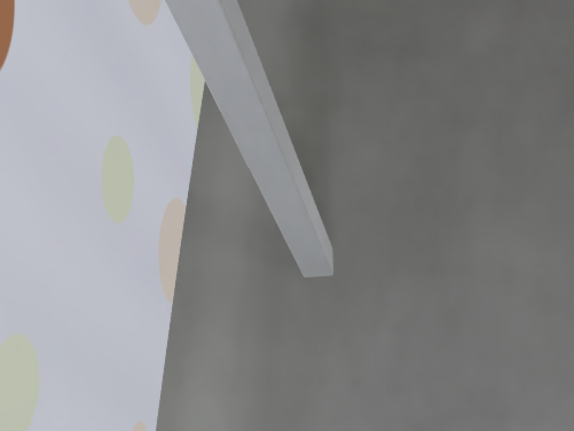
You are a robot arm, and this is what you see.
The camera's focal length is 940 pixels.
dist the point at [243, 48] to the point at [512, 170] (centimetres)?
About 44.7 centimetres.
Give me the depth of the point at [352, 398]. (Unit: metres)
About 0.875 metres.
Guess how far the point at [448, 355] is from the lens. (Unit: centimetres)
About 87.3 centimetres.
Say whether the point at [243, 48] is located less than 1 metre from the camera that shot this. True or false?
True.
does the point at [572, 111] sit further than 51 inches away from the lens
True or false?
False.
